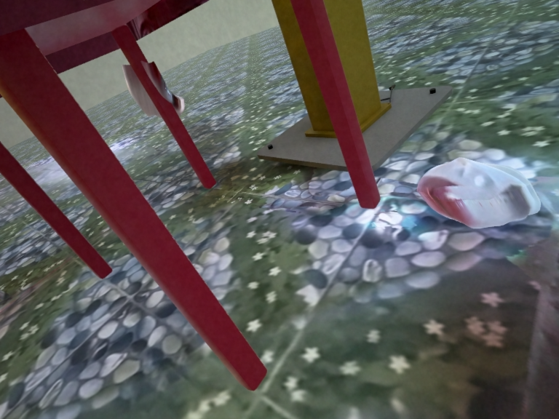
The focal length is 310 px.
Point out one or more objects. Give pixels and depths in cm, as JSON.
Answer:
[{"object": "white plastic bag", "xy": [488, 196], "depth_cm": 43.8}]

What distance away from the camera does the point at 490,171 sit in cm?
45.5

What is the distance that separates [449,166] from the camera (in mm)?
490

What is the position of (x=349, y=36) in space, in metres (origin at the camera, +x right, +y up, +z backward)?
(0.173, 0.426, -0.764)

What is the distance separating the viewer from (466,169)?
0.466 metres

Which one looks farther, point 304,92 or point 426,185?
point 304,92

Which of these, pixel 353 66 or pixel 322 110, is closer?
pixel 353 66

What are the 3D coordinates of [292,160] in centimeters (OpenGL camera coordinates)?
(3.8, 13.9, -87.8)

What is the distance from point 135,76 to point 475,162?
0.808m

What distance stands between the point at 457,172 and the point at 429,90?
53.4cm

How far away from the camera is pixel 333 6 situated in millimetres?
710

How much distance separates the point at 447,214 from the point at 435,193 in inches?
2.05

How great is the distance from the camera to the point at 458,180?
1.524ft

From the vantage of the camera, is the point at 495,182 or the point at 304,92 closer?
the point at 495,182

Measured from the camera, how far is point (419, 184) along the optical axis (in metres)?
0.529

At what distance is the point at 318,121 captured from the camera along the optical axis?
917 mm

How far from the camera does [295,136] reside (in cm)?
101.0

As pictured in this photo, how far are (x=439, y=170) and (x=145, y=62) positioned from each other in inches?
28.05
